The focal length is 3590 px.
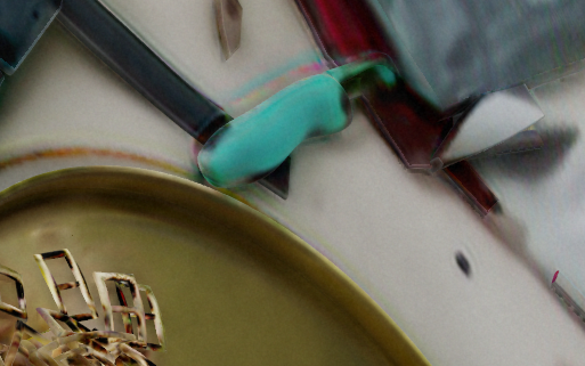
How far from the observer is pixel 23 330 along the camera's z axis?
128.7 centimetres

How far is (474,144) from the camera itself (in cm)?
156.2

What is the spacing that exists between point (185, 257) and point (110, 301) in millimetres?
56

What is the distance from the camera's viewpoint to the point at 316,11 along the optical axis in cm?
153.7

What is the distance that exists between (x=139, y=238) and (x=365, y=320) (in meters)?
0.119

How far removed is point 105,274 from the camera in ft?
4.376

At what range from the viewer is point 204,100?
1.443m

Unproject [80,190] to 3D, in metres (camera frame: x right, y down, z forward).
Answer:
(-0.080, 0.003, 1.358)

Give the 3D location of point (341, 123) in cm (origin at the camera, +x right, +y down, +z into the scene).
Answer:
(2.0, -2.5, 150.0)

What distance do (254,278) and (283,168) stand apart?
0.068 meters

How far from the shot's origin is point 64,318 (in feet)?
4.296

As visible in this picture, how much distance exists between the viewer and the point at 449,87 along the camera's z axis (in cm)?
156.8

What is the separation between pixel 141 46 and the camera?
1429 mm

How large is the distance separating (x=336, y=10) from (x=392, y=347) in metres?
0.175
